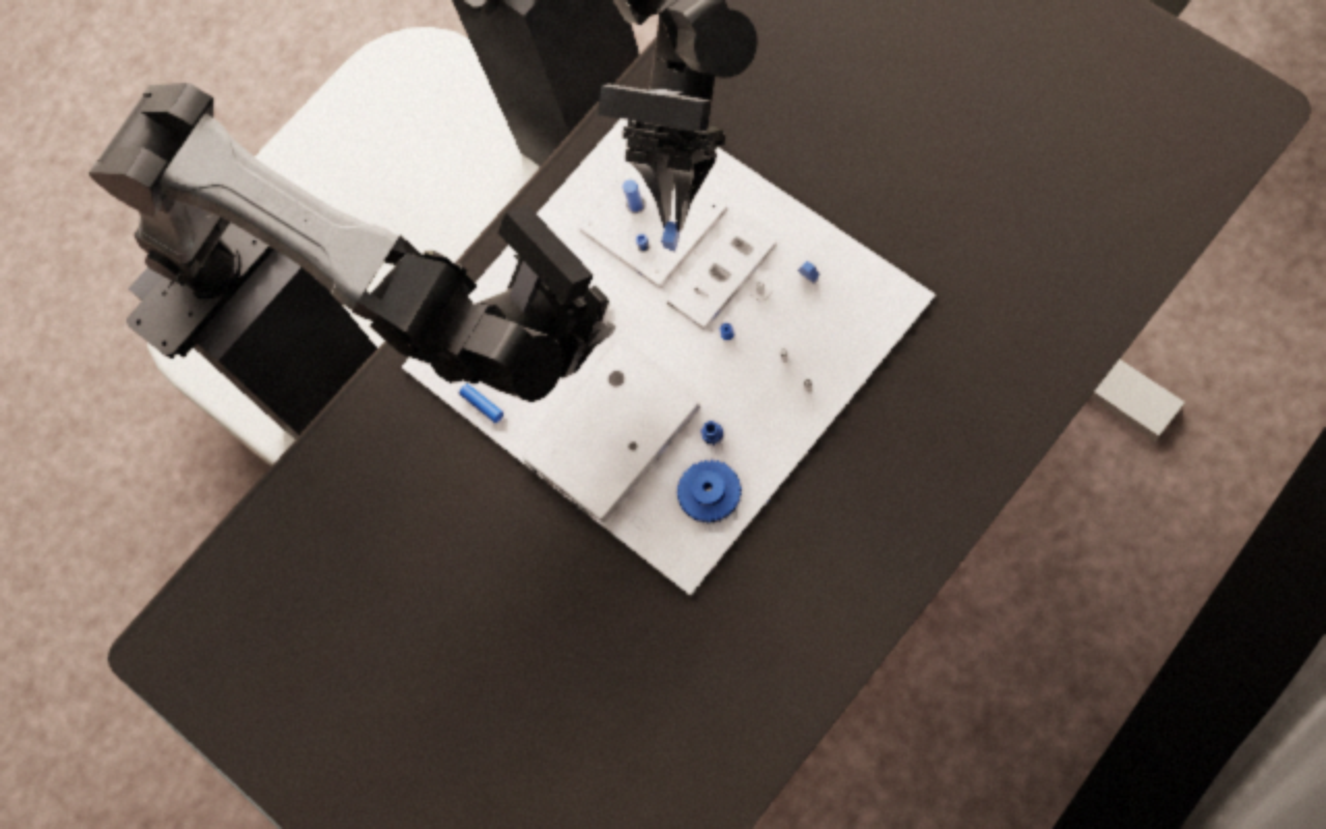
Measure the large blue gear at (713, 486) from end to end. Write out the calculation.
True size ~ 6.2 cm
Edges: (686, 513), (732, 468)
Size in pixels = sqrt((732 - 686)**2 + (513 - 468)**2) = 64 px
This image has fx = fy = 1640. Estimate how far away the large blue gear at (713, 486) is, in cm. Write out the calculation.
Depth = focal length * true size / size in pixels = 1640 * 6.2 / 64 = 158.9 cm
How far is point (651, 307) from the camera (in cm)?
165.7
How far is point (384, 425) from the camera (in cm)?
166.1
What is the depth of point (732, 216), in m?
1.68
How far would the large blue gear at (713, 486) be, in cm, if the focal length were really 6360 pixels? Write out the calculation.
Depth = focal length * true size / size in pixels = 6360 * 6.2 / 64 = 616.1 cm
